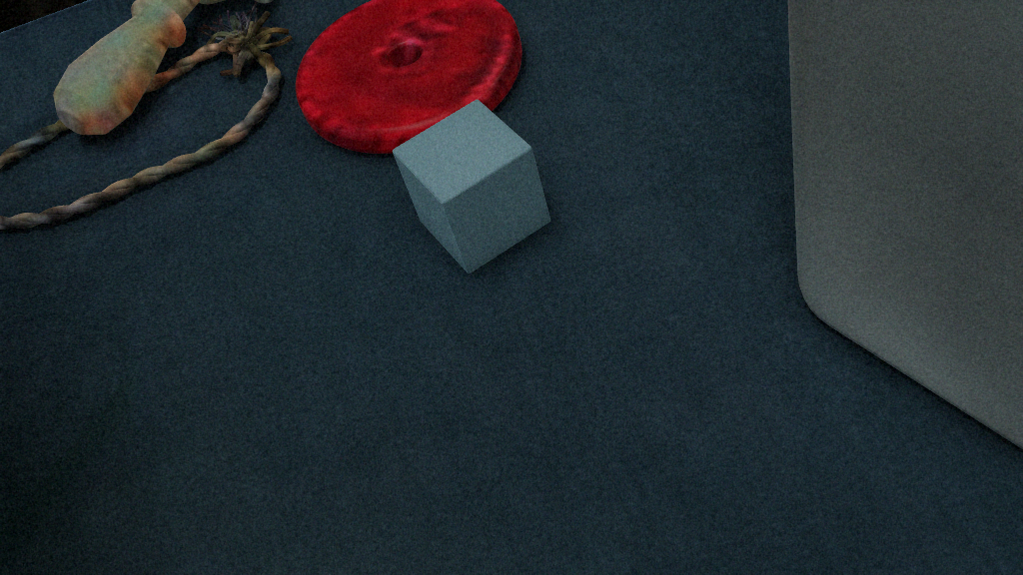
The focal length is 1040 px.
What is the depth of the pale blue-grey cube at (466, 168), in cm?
35.9
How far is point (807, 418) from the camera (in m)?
0.302
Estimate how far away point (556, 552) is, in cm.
29.1
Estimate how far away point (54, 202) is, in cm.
43.6
